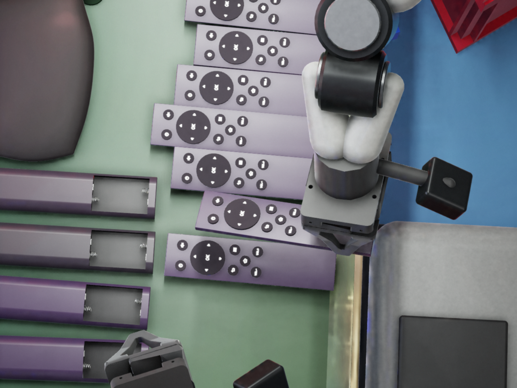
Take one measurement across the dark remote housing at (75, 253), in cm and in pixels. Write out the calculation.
Actual size ~ 4.3 cm
Edges: (75, 269), (77, 226)
Size in the image = sqrt((77 - 75)**2 + (269 - 226)**2) = 43 px
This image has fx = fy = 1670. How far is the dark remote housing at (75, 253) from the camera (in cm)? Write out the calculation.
Distance from the camera = focal length * actual size / size in the image = 1670 * 4.3 / 43 = 167.0 cm
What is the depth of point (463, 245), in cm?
231.2
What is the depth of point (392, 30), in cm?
135.6
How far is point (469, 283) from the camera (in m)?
2.30
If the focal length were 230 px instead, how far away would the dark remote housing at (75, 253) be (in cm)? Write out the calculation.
Distance from the camera = focal length * actual size / size in the image = 230 * 4.3 / 43 = 23.0 cm
